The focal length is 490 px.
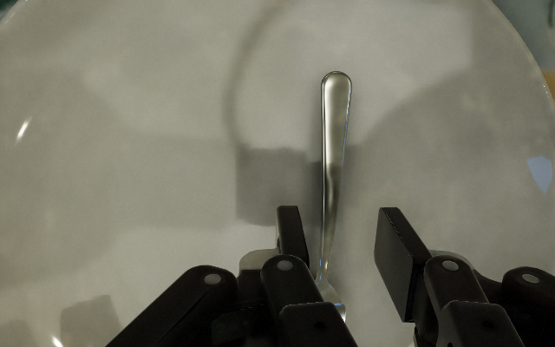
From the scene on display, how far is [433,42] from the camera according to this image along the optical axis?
16.3 cm

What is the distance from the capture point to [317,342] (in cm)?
9.1

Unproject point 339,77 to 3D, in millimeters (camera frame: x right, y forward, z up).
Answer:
(22, 174, 34)

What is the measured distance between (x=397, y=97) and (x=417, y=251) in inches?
2.50

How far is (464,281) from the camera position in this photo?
12.0cm

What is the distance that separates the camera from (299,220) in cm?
15.5

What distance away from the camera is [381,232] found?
16.7 cm

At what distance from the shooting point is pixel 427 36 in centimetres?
16.2

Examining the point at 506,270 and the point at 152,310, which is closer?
the point at 152,310

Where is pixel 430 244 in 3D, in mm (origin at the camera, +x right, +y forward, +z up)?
(63, 199, -29)

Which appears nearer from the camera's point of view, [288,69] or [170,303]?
[170,303]

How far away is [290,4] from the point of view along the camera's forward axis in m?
0.16

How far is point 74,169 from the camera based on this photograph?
179 millimetres

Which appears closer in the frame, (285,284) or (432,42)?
(285,284)

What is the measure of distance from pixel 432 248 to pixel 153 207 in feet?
0.37

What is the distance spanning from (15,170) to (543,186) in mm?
187

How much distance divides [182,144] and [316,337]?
0.352 ft
